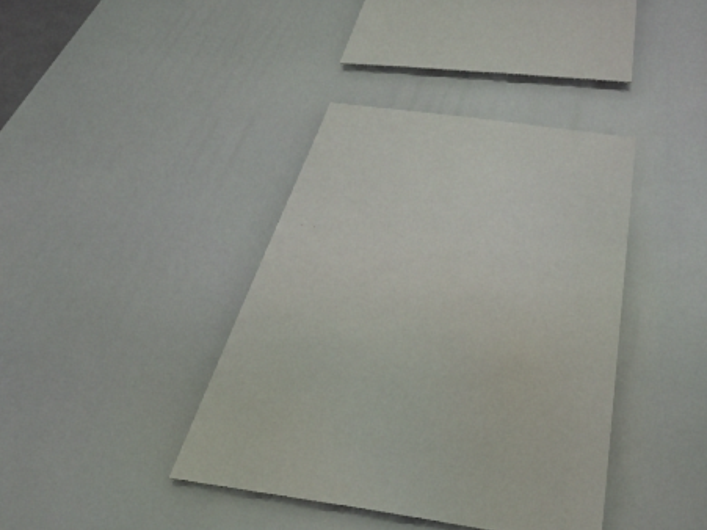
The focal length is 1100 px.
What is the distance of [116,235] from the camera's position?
0.303 m

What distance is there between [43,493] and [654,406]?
13.8 centimetres

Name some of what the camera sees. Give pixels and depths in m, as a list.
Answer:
- postcard (392,243): 0.290 m

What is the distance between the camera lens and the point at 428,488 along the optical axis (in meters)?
0.233

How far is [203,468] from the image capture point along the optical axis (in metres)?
0.241

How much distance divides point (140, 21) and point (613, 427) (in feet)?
0.759

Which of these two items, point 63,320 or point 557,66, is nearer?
point 63,320

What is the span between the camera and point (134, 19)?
390mm

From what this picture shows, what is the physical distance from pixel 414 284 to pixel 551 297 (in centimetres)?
3.4

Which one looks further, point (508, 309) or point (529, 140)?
point (529, 140)

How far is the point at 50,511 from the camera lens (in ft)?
0.778

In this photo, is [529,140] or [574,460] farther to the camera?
[529,140]

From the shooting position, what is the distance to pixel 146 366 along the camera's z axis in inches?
10.51

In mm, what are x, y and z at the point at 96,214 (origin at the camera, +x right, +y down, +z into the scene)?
(-73, -14, 311)

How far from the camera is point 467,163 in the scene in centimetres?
31.3

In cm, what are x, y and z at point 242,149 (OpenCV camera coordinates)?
(-3.3, -3.5, 32.9)

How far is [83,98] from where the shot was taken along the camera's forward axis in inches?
13.96

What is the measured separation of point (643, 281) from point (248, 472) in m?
0.112
